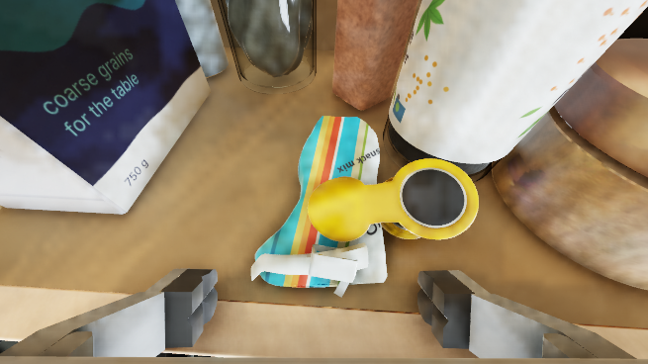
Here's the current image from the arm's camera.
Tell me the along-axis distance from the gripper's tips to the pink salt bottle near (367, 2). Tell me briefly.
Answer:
Close to 5.8 centimetres.
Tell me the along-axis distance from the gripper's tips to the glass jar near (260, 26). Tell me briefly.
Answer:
Close to 8.3 centimetres.
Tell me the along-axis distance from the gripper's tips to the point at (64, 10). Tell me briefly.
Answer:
Close to 1.2 centimetres.
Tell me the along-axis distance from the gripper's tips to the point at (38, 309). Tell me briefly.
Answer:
Close to 0.8 centimetres.
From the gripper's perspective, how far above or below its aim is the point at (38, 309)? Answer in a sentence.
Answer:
Nudge it 1.4 centimetres down.
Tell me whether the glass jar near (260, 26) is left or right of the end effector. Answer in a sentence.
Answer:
It's left for the glass jar near (260, 26).
